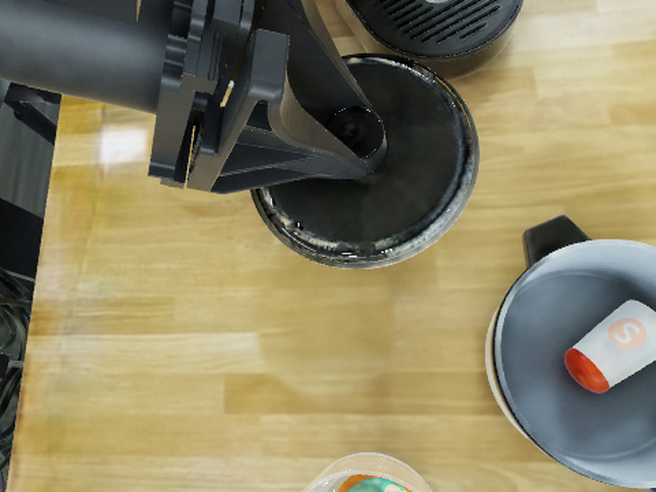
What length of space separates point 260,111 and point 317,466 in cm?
24.0

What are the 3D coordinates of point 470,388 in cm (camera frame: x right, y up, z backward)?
(9.0, -9.0, -33.6)

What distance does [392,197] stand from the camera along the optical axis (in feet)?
0.87

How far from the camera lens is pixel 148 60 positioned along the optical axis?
170 mm

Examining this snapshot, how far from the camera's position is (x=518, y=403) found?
0.33 m

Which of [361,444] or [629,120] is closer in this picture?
[361,444]

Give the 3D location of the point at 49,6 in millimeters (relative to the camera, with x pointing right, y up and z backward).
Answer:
(-84, 73, -157)

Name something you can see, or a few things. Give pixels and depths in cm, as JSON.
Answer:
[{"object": "white tapered cylinder", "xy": [632, 351], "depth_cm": 29.9}]

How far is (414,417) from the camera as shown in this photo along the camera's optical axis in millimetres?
336

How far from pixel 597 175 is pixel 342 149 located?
0.22m

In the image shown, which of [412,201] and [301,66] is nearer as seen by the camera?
[301,66]

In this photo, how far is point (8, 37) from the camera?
0.521 feet

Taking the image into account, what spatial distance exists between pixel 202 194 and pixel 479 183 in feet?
0.66

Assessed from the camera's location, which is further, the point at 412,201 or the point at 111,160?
the point at 111,160

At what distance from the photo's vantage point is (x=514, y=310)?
1.124 feet

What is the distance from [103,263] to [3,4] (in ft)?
0.85

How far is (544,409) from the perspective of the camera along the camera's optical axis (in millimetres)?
326

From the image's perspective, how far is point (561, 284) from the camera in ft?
1.13
